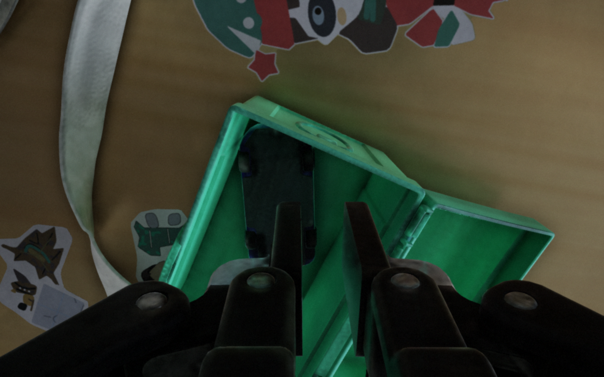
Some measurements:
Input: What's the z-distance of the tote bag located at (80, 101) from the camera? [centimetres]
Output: Depth: 19.9 centimetres.
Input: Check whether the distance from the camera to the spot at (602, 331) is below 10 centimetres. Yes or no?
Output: yes
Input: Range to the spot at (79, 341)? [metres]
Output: Maybe 0.067 metres.
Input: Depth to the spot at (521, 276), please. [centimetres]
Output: Roughly 20.9 centimetres from the viewpoint.
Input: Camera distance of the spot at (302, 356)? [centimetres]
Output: That's 21.2 centimetres.
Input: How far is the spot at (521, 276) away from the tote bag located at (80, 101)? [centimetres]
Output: About 21.2 centimetres apart.
